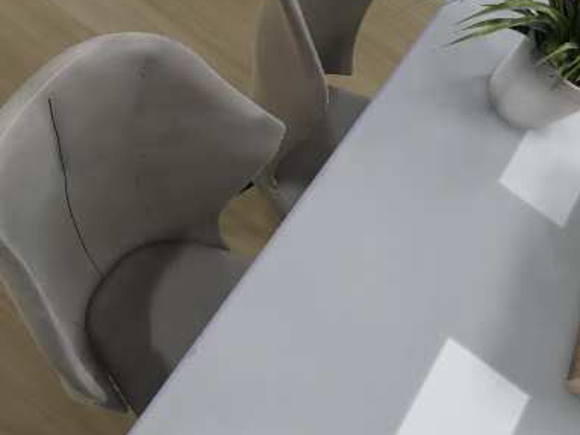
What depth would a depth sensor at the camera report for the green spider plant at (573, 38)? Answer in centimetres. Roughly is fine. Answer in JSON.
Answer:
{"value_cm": 86}
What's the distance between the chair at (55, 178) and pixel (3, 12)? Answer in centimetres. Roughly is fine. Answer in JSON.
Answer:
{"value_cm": 119}
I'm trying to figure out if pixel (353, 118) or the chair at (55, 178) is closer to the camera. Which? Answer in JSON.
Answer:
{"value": "chair at (55, 178)"}
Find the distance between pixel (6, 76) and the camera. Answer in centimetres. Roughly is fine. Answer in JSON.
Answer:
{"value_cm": 150}
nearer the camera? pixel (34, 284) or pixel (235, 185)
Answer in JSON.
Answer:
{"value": "pixel (34, 284)"}
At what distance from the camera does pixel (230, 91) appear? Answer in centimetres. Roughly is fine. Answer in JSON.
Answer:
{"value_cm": 66}
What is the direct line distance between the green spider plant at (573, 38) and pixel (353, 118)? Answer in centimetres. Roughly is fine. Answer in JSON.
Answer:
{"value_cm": 43}
